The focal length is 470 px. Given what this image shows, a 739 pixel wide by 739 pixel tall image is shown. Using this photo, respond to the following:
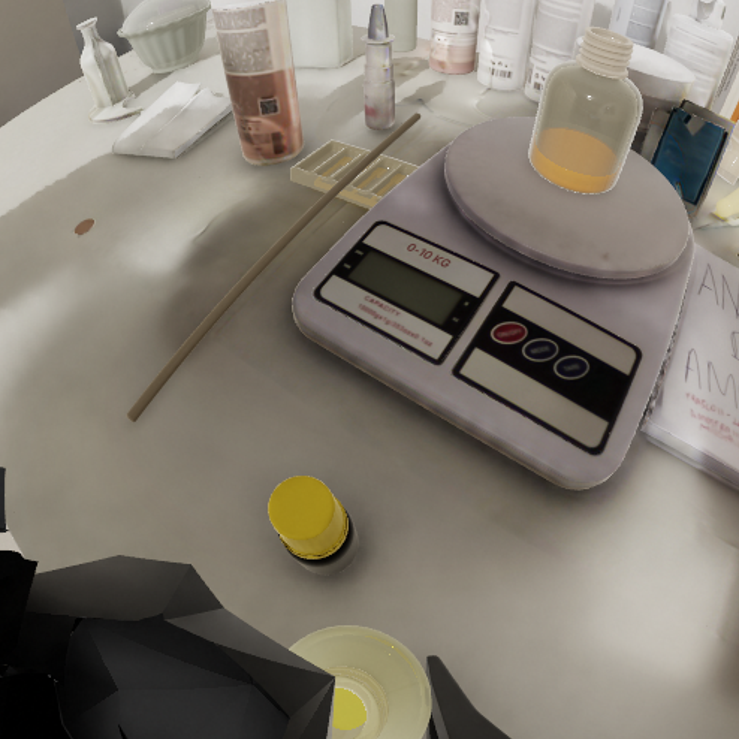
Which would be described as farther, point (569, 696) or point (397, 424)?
point (397, 424)

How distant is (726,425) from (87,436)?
12.19 inches

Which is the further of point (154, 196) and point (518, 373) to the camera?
point (154, 196)

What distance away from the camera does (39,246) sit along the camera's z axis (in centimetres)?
28.6

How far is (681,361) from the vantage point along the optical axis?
19.6cm

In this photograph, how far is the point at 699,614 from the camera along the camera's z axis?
0.462 ft

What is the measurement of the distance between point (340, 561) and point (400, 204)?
0.179 m

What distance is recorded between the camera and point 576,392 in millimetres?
179

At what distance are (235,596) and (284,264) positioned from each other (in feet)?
0.568

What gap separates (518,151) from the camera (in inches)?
9.68

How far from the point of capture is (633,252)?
0.200 metres

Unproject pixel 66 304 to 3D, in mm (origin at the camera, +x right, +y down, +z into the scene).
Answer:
(-191, -40, 250)

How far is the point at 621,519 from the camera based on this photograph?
0.168 m

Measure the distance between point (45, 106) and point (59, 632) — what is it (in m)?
0.735

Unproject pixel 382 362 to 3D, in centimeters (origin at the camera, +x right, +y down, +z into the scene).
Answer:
(0.5, -0.3, 19.7)

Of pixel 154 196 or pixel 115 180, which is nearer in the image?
pixel 154 196

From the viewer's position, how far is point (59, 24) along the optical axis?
108.5 centimetres
